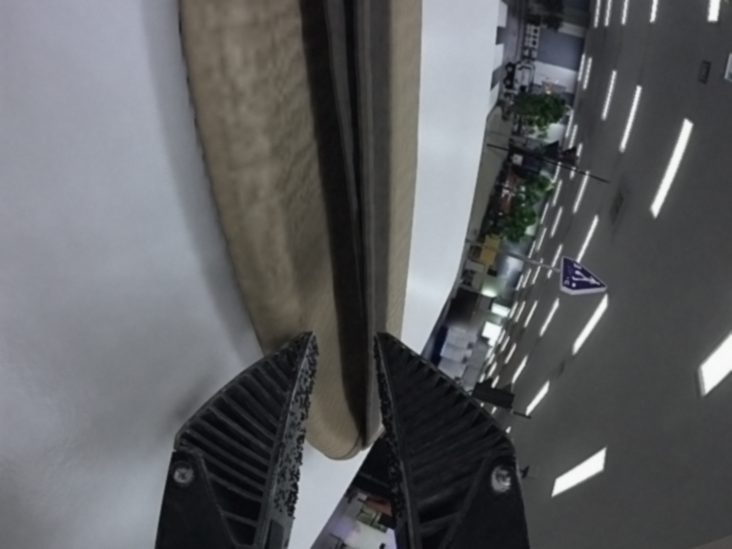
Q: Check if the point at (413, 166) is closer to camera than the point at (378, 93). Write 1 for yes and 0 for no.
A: 0
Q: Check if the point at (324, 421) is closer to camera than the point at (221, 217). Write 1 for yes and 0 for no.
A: 0
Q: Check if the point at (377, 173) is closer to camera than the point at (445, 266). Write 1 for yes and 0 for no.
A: 1
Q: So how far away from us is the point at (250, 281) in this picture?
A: ~0.088 m
